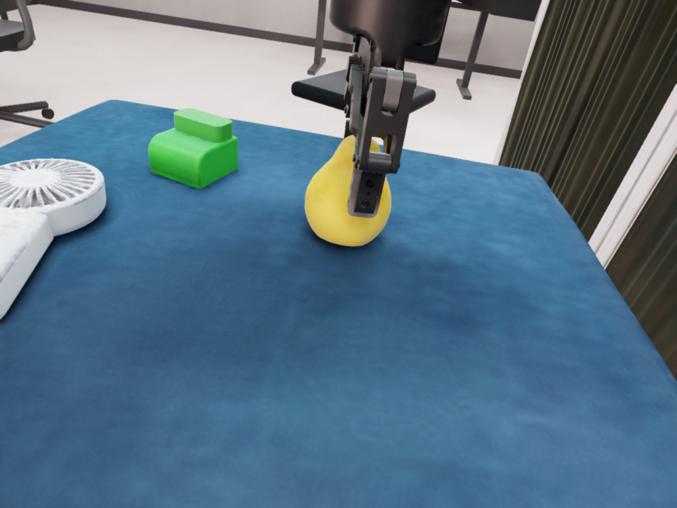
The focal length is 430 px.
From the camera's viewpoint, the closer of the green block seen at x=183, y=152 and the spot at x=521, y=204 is the green block seen at x=183, y=152.
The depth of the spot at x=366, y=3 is 9.7 inches.
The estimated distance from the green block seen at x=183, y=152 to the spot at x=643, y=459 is 16.4 inches.
